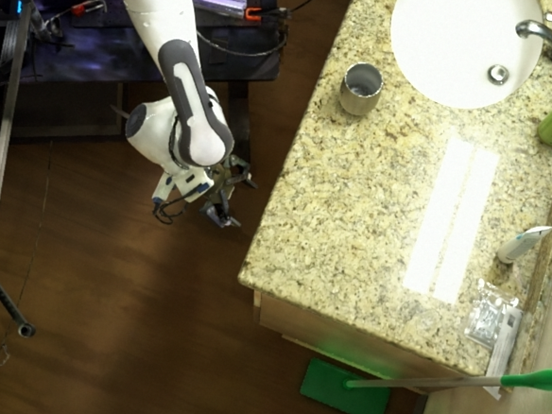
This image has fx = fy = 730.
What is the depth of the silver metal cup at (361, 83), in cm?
152.9
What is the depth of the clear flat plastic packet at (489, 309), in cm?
147.2
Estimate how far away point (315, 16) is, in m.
2.624
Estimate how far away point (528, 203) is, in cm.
152.0
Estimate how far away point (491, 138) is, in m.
1.571
